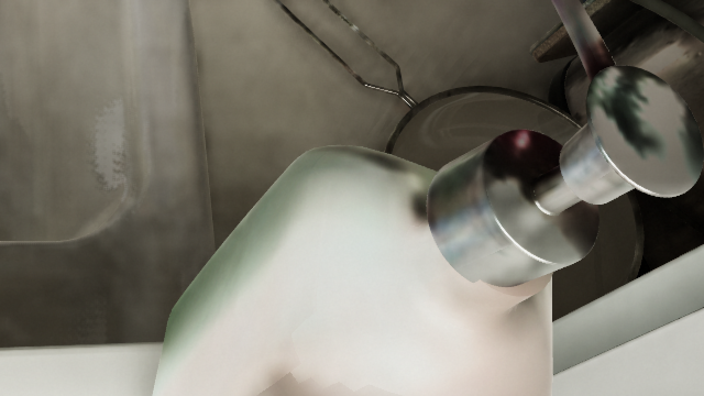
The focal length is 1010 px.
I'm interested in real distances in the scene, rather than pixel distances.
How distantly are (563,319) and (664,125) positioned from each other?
0.14m

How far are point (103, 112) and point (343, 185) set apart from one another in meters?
0.50

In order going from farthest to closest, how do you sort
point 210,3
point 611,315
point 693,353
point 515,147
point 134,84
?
point 210,3
point 134,84
point 611,315
point 693,353
point 515,147

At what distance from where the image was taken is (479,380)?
22.5 cm

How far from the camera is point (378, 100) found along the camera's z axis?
77.6 cm

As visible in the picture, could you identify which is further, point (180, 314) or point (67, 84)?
point (67, 84)

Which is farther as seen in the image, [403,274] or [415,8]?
[415,8]

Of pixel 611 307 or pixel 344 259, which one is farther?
pixel 611 307

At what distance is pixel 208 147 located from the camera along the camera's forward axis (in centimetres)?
68.9

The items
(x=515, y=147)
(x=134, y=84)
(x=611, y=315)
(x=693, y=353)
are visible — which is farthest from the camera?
(x=134, y=84)

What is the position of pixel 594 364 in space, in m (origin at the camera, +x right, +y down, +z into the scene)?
(0.071, 0.049, 0.298)

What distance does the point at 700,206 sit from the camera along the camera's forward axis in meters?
0.75

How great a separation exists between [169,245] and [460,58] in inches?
12.68

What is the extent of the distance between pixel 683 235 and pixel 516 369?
58.1 centimetres

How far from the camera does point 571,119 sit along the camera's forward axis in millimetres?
767

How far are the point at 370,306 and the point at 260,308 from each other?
0.101 feet

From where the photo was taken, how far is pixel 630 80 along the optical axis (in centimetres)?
18.5

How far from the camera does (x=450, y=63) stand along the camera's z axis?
827mm

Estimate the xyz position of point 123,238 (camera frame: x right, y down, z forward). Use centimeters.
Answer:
(-14.1, 2.5, 62.5)

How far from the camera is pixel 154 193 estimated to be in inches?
25.22

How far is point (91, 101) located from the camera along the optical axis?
722 mm

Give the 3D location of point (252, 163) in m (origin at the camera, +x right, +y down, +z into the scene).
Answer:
(-0.069, -0.024, 0.701)

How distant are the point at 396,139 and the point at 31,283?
0.871ft
